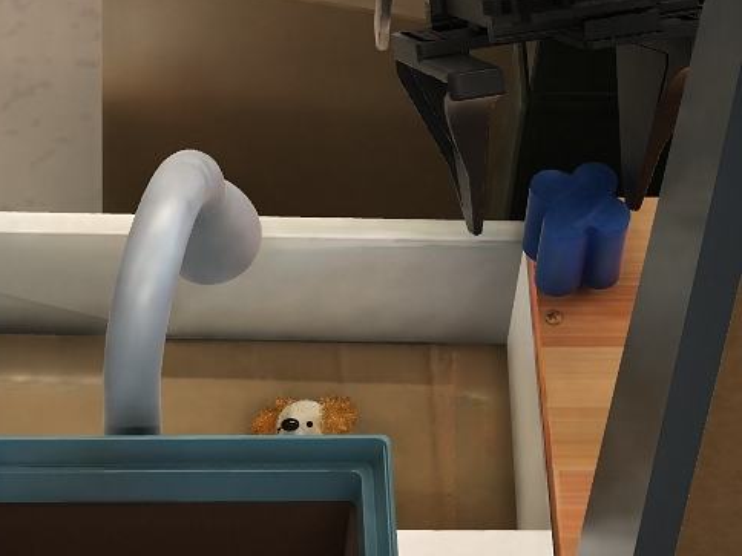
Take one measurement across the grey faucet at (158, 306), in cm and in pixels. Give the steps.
True size ≈ 9.4 cm
Edges: (102, 419), (223, 177)
Apparent size = √((223 - 102)² + (419 - 177)²) = 271 px
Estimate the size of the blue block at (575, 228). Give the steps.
True size ≈ 4.9 cm
Edges: (566, 173), (586, 286)
Apparent size = √((586 - 566)² + (286 - 173)²) = 115 px
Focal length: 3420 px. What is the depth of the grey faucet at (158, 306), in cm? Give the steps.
Depth = focal length · true size / apparent size = 3420 · 9.4 / 271 = 118.6 cm
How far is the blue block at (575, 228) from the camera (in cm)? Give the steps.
Depth = focal length · true size / apparent size = 3420 · 4.9 / 115 = 145.7 cm
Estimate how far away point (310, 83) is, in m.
1.943
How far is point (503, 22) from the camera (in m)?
1.277
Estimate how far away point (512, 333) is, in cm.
146.6
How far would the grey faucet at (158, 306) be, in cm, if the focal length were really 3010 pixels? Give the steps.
Depth = focal length · true size / apparent size = 3010 · 9.4 / 271 = 104.4 cm
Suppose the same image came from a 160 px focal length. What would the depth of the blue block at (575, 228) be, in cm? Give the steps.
Depth = focal length · true size / apparent size = 160 · 4.9 / 115 = 6.8 cm
